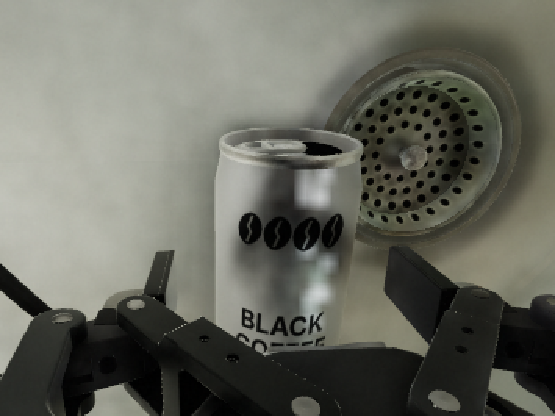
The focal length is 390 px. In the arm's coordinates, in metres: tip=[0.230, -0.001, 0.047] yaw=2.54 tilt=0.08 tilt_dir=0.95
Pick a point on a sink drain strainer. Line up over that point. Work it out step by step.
Sink drain strainer: pixel (416, 113)
Going straight down, the gripper lands at: (265, 232)
Error right in the image ≈ 0.077 m
Error up in the image ≈ 0.056 m
Image right, in the arm's axes = (cos(yaw), sin(yaw)) = (cos(2.54), sin(2.54)) = (-0.824, 0.566)
Image up, in the arm's axes = (-sin(yaw), cos(yaw)) = (-0.566, -0.824)
Move = error right * image right + error up * image up = 0.077 * (-0.824, 0.566) + 0.056 * (-0.566, -0.824) = (-0.095, -0.003) m
Target = tip + move = (0.230, -0.001) + (-0.095, -0.003) = (0.135, -0.004) m
Distance to move = sqrt((-0.095)^2 + (-0.003)^2) = 0.095 m
Lined up already (within 0.02 m)? 0.095 >= 0.02, so no
